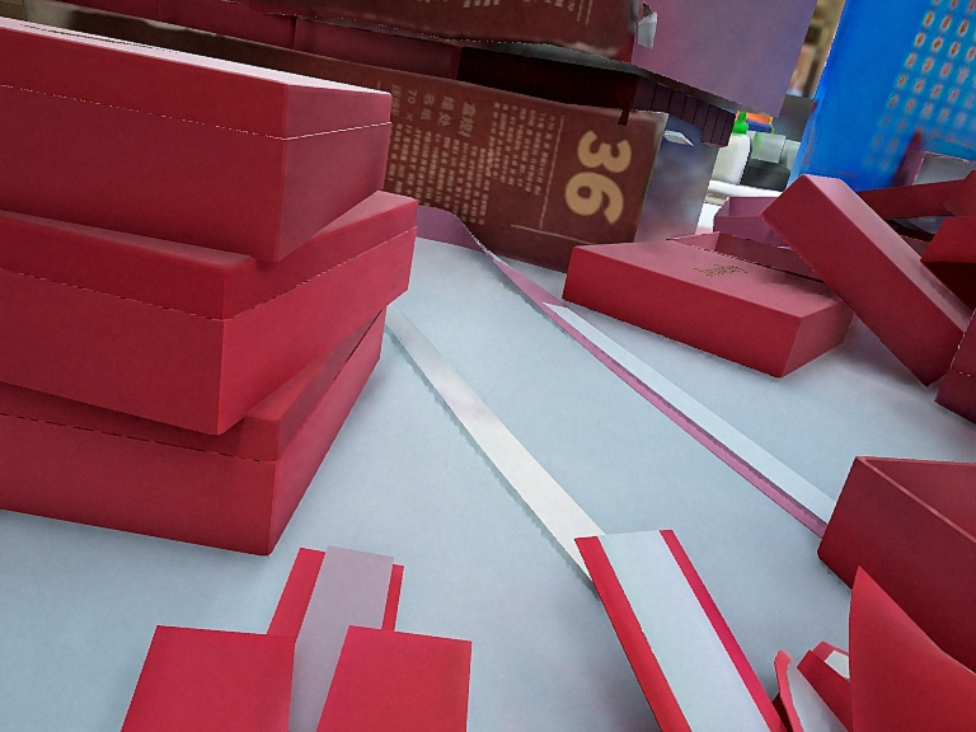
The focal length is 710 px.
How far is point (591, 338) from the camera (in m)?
0.24
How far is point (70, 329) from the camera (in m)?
0.09
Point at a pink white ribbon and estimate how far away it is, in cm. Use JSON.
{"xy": [817, 503], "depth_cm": 15.2}
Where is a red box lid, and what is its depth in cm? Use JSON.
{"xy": [662, 282], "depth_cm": 25.7}
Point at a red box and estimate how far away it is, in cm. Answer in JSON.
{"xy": [89, 153], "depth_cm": 8.8}
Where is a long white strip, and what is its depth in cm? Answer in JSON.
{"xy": [510, 451], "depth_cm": 14.8}
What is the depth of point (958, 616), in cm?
10.5
